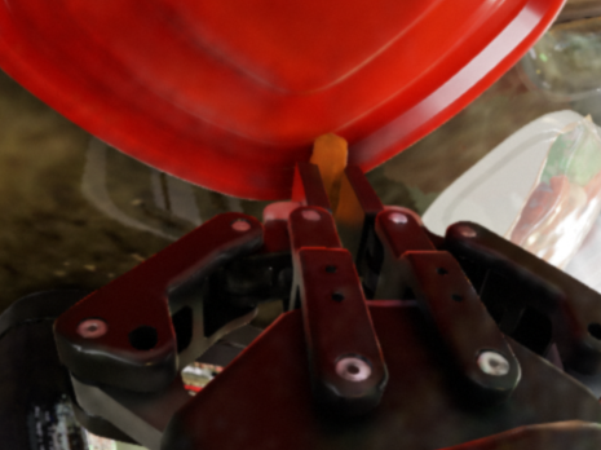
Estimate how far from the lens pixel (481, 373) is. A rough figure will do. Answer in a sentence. The distance from the camera to pixel (481, 373) comes out to 3 inches.
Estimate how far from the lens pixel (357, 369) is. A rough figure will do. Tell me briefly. The distance from the camera to pixel (357, 369) is 3 inches.
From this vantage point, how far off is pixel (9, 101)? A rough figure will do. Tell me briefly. The camera depth at pixel (9, 101) is 5 inches.
